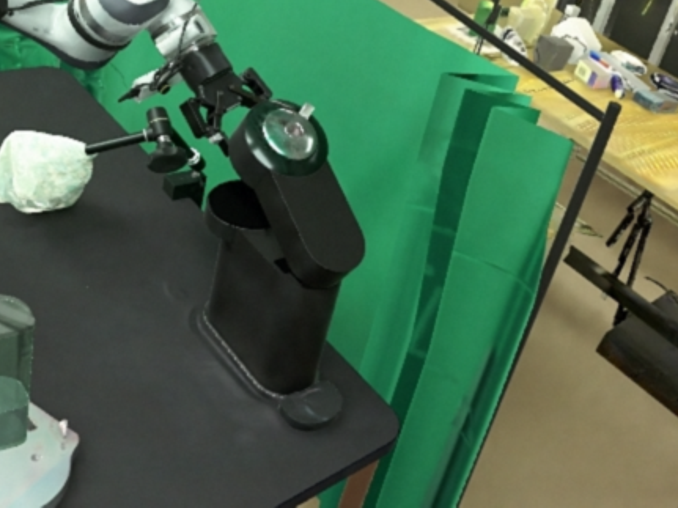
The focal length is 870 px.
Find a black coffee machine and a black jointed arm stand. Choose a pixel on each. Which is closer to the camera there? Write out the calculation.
Black coffee machine: at (283, 214), depth ≈ 125.7 cm
Black jointed arm stand: at (173, 184), depth ≈ 174.0 cm
Comparison: 125.7 < 174.0
Closer to the camera: black coffee machine
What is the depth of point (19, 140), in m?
1.473
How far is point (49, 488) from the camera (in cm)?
112.3
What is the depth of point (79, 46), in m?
1.264
